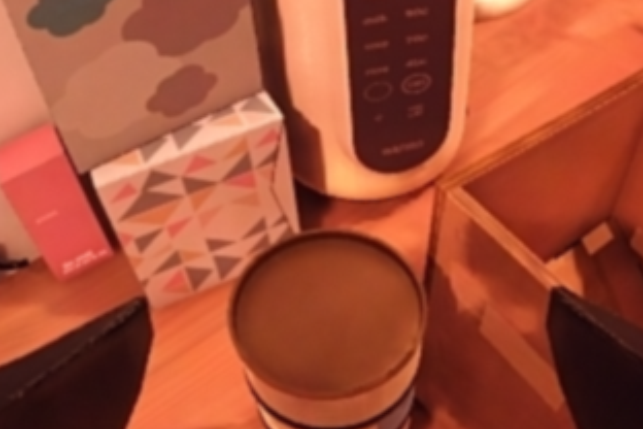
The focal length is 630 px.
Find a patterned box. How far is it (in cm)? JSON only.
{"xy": [163, 203], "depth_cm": 34.6}
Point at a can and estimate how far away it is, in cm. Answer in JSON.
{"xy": [326, 320], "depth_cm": 20.6}
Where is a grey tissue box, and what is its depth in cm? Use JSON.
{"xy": [132, 11], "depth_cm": 28.8}
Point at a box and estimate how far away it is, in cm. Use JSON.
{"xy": [38, 168], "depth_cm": 36.0}
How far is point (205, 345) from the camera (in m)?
0.38
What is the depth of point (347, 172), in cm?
41.8
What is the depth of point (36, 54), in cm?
27.2
